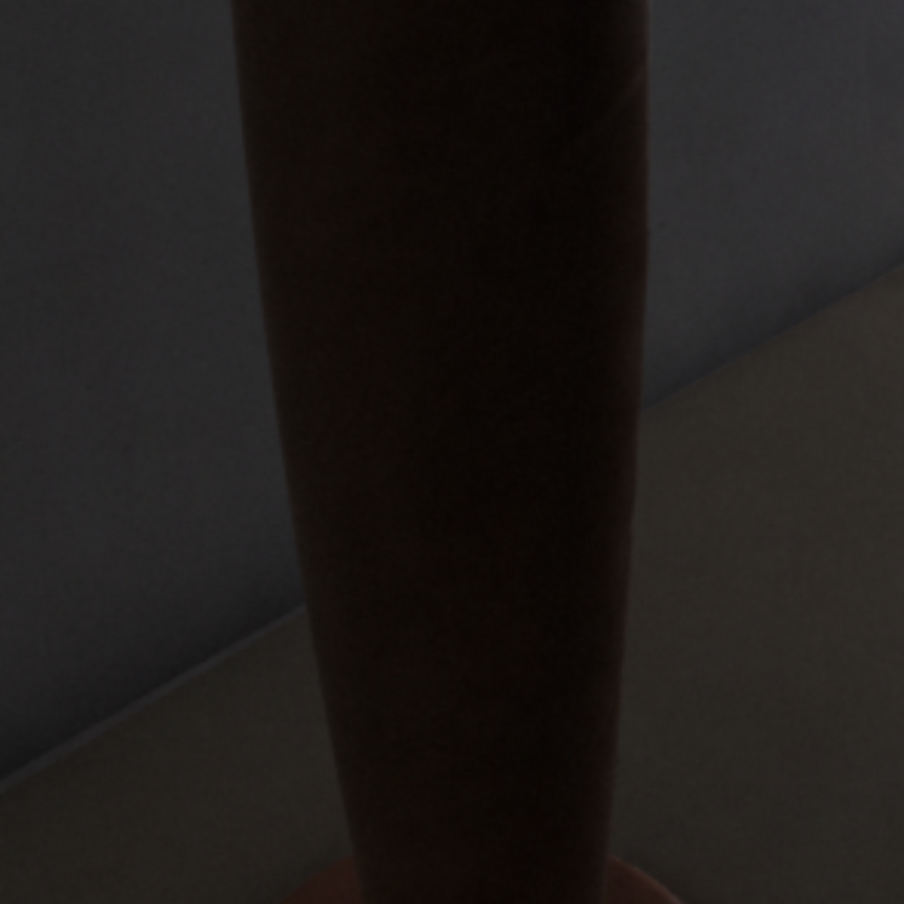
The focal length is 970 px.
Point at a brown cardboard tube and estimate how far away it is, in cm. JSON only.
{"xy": [476, 53], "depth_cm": 8.6}
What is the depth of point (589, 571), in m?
0.125
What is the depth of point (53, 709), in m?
0.302
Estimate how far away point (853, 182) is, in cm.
65.9
